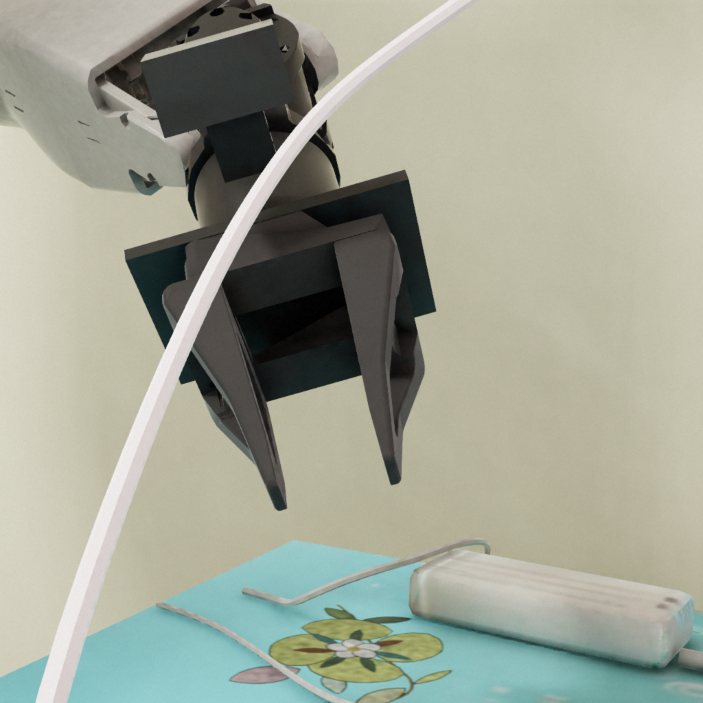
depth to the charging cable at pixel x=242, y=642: 24.9 in
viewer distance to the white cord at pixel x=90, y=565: 6.2 in
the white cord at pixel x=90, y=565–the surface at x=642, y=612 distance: 20.4 in
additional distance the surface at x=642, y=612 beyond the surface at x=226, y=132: 8.8 in
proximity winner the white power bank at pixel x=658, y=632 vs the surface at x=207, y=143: the surface at x=207, y=143
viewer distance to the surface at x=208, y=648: 24.8 in
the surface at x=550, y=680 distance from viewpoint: 23.8 in
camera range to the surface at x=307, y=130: 9.4 in
